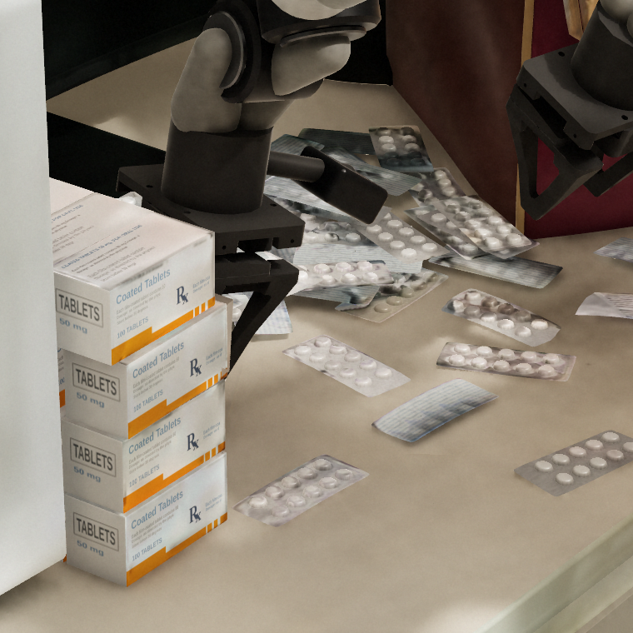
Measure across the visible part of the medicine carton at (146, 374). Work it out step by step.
Real span ≈ 9.7 cm
Edge pixels: (65, 405), (230, 344)
Span in the image = sqrt((230 - 65)^2 + (405 - 344)^2) = 176 px
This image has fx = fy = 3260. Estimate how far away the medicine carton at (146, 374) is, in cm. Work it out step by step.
Depth = focal length * real span / span in the image = 3260 * 9.7 / 176 = 179.7 cm
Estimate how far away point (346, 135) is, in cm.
223.8
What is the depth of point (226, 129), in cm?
178.6
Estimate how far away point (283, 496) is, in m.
1.80
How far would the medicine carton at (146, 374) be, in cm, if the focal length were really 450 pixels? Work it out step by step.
Depth = focal length * real span / span in the image = 450 * 9.7 / 176 = 24.8 cm
